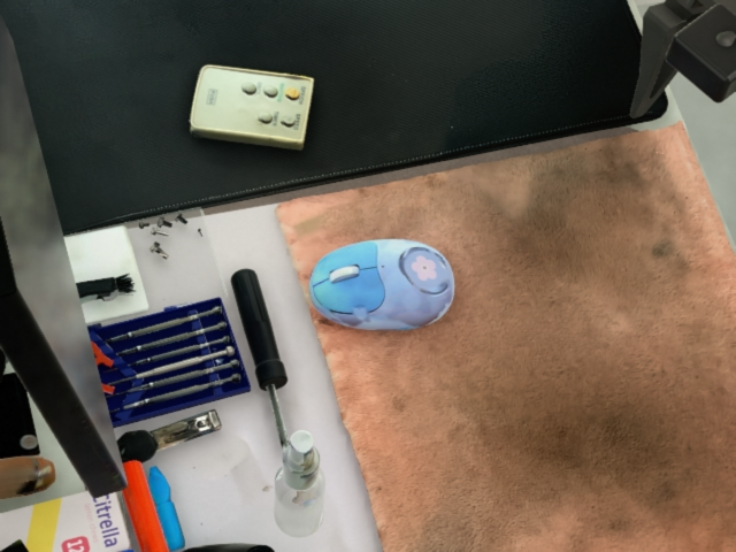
What's the spatial distance between the light blue mouse at (413, 273) and the black handled screwdriver at (263, 336)? Approximately 0.10 metres.
distance camera the beige remote control at (270, 115) Around 1.34 metres.
Can you measure the nail clipper at (209, 423) to the clear spray bottle at (307, 518)? Somewhere around 0.10 metres.
Quick check: how far is the surface at (243, 488) from the beige remote control at (270, 115)? Estimated: 0.26 metres.
Where along the depth axis is the black handled screwdriver at (263, 336), counting from the camera? Estimated at 1.26 metres.
Checking: how far is the light blue mouse at (413, 273) from my camera right now? Approximately 1.27 metres.
